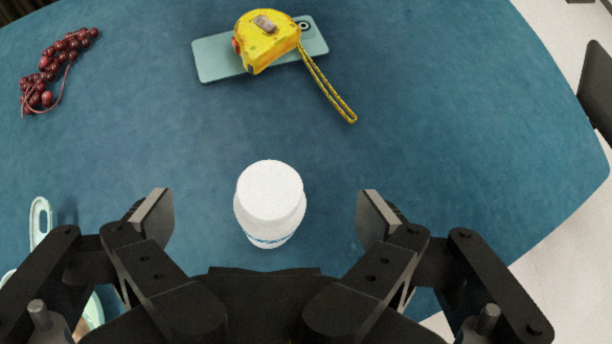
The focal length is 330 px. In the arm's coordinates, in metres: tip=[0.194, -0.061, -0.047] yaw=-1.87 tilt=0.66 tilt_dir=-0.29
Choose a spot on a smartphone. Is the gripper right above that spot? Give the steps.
Smartphone: at (210, 54)
Spot straight below the gripper: (265, 215)
Offset right in the image ≈ -0.068 m
Offset up in the image ≈ 0.219 m
Image right, in the arm's axes = (cos(yaw), sin(yaw)) = (cos(-1.87), sin(-1.87)) = (-0.295, -0.956)
Image up, in the arm's axes = (-sin(yaw), cos(yaw)) = (0.956, -0.295)
Move = offset right · image right + offset up · image up = -0.068 · (-0.295, -0.956) + 0.219 · (0.956, -0.295) = (0.229, 0.000) m
New position = tip + move = (0.194, -0.061) + (0.229, 0.000) = (0.423, -0.061) m
Length of the move = √(0.229² + 0.000²) = 0.229 m
Lined up (within 0.02 m)? 0.229 ≥ 0.02, so no
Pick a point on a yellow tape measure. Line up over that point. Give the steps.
Yellow tape measure: at (262, 35)
Spot straight below the gripper: (265, 215)
Offset right in the image ≈ -0.005 m
Offset up in the image ≈ 0.220 m
Image right, in the arm's axes = (cos(yaw), sin(yaw)) = (cos(-1.87), sin(-1.87)) = (-0.295, -0.956)
Image up, in the arm's axes = (-sin(yaw), cos(yaw)) = (0.956, -0.295)
Move = offset right · image right + offset up · image up = -0.005 · (-0.295, -0.956) + 0.220 · (0.956, -0.295) = (0.212, -0.060) m
New position = tip + move = (0.194, -0.061) + (0.212, -0.060) = (0.406, -0.121) m
Length of the move = √(0.212² + (-0.060)²) = 0.220 m
Already lined up (within 0.02 m)? 0.220 ≥ 0.02, so no
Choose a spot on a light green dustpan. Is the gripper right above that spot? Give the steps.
Light green dustpan: at (39, 206)
Spot straight below the gripper: (265, 215)
Offset right in the image ≈ -0.238 m
Offset up in the image ≈ 0.016 m
Image right, in the arm's axes = (cos(yaw), sin(yaw)) = (cos(-1.87), sin(-1.87)) = (-0.295, -0.956)
Image up, in the arm's axes = (-sin(yaw), cos(yaw)) = (0.956, -0.295)
Move = offset right · image right + offset up · image up = -0.238 · (-0.295, -0.956) + 0.016 · (0.956, -0.295) = (0.086, 0.223) m
New position = tip + move = (0.194, -0.061) + (0.086, 0.223) = (0.280, 0.162) m
Length of the move = √(0.086² + 0.223²) = 0.239 m
Lined up (within 0.02 m)? 0.239 ≥ 0.02, so no
